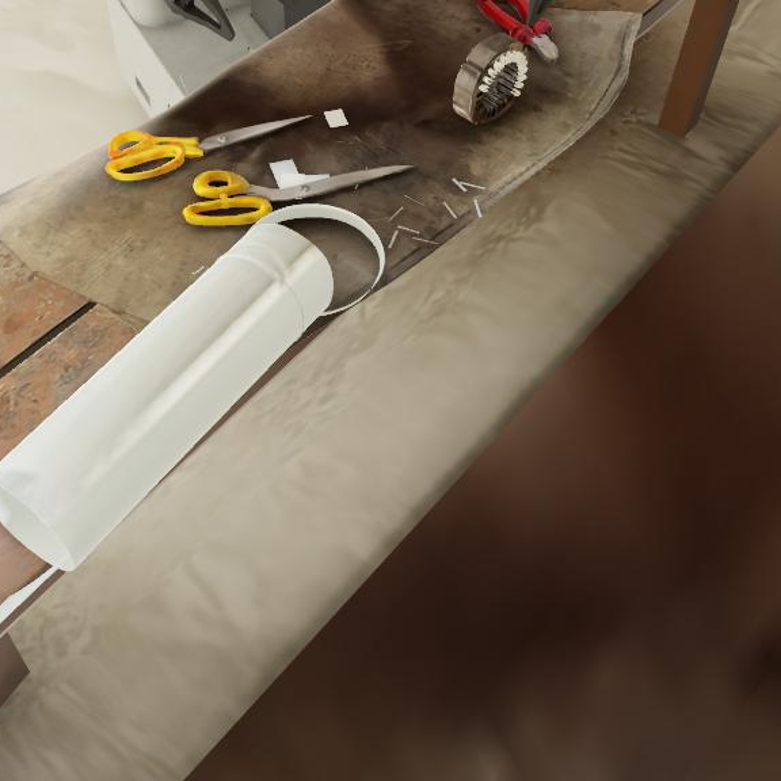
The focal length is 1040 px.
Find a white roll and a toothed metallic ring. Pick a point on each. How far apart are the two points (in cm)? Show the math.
White roll: at (153, 389), depth ≈ 83.9 cm
Toothed metallic ring: at (468, 86), depth ≈ 115.7 cm
Offset in the image plane ≈ 44.9 cm
Depth offset = 115.7 - 83.9 = 31.8 cm
Total distance = √(offset in the image plane² + depth offset²) = √(44.9² + 31.8²) = 55.0 cm
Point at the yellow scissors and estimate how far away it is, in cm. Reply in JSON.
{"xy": [259, 198], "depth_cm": 112.4}
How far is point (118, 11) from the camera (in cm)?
181.0
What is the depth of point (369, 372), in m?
1.598
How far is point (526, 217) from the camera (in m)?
1.815
